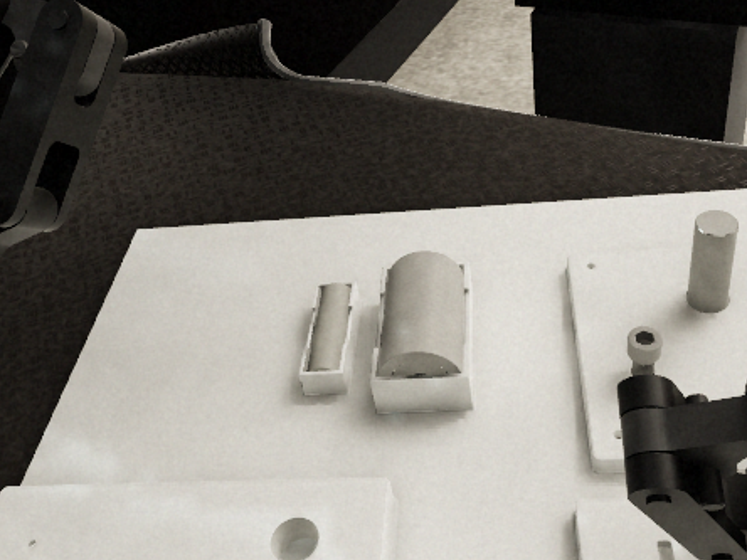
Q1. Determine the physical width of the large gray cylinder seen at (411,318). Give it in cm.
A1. 3.3 cm.

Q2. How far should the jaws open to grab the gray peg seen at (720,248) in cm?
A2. 1.6 cm.

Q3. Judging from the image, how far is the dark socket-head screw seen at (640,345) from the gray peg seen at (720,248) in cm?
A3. 5.1 cm.

